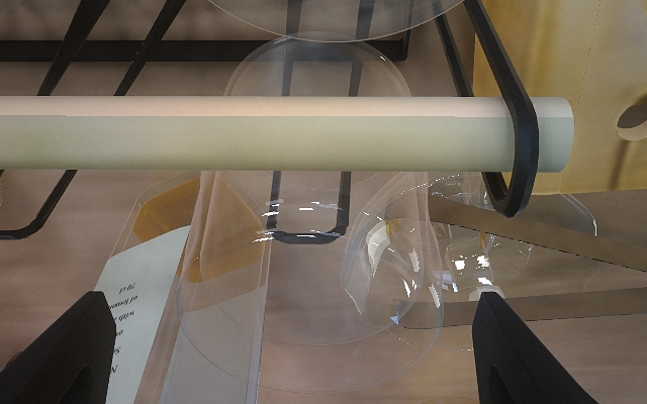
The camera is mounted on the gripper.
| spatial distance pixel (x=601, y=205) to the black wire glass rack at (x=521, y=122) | 276 millimetres. |
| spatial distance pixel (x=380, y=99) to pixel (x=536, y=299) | 244 millimetres. |
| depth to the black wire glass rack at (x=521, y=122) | 89 millimetres. |
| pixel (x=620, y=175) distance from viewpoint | 229 millimetres. |
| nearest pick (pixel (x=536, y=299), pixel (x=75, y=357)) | Pixel (x=75, y=357). |
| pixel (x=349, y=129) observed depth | 96 millimetres. |
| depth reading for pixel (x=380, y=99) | 98 millimetres. |
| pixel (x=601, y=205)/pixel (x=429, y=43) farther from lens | Pixel (x=601, y=205). |
